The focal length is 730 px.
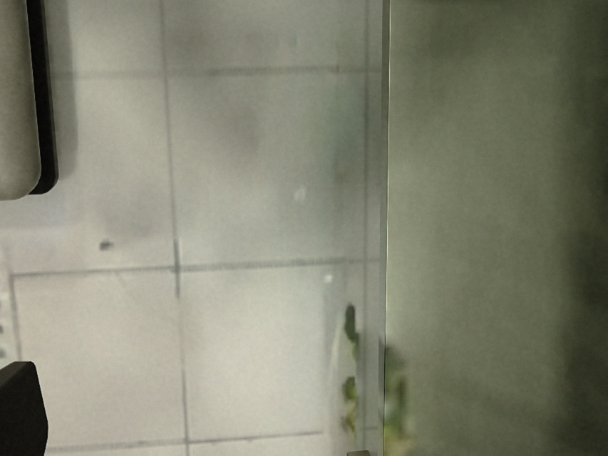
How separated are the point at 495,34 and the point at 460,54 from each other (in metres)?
0.049

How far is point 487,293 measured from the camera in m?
0.966

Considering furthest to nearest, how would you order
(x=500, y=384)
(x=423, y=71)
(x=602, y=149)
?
1. (x=500, y=384)
2. (x=602, y=149)
3. (x=423, y=71)

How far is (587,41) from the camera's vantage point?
2.961 feet

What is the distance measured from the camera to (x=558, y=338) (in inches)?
39.28

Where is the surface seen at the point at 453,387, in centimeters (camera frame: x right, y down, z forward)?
(20.3, 21.7, 99.3)

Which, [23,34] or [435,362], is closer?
[23,34]

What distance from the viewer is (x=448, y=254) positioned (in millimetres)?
945

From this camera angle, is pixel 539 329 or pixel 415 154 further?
pixel 539 329

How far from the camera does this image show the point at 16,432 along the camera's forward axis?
9.7 centimetres

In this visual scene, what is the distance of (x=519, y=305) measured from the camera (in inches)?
38.46

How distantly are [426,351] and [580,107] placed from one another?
1.210ft

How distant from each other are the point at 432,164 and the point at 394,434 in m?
0.372

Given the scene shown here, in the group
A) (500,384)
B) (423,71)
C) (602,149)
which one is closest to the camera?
(423,71)

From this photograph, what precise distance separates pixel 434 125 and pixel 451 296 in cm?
22.7

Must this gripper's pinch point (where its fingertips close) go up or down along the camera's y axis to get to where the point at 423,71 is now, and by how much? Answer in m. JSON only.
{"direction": "up", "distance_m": 0.213}

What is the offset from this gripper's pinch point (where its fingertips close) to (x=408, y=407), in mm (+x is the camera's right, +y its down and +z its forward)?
(135, 218, 882)

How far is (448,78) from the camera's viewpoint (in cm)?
88.9

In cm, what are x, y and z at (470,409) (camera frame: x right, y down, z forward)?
(22.9, 24.9, 100.5)

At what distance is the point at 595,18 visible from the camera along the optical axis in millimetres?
897

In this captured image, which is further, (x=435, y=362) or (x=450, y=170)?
(x=435, y=362)

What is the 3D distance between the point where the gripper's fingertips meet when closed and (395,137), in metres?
0.807

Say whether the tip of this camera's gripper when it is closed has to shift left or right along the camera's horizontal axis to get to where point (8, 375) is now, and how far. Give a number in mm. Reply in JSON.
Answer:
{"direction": "left", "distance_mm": 45}

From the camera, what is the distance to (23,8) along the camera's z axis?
887mm

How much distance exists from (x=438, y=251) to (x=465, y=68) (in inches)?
9.11

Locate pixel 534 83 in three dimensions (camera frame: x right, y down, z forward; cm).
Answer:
(28.4, -17.8, 90.6)

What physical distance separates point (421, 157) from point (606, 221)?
10.58 inches
